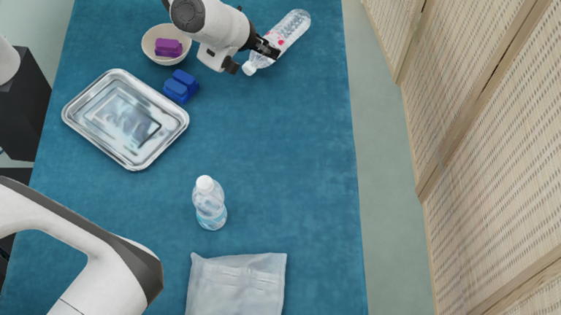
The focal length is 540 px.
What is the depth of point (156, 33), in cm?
133.8
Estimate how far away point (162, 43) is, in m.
1.30
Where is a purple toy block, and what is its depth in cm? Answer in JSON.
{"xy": [177, 49], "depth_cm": 130.6}
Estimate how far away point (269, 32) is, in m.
1.32
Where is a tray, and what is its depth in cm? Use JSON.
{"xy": [123, 104], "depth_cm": 127.2}
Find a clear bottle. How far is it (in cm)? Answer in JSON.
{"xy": [281, 39], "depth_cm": 131.0}
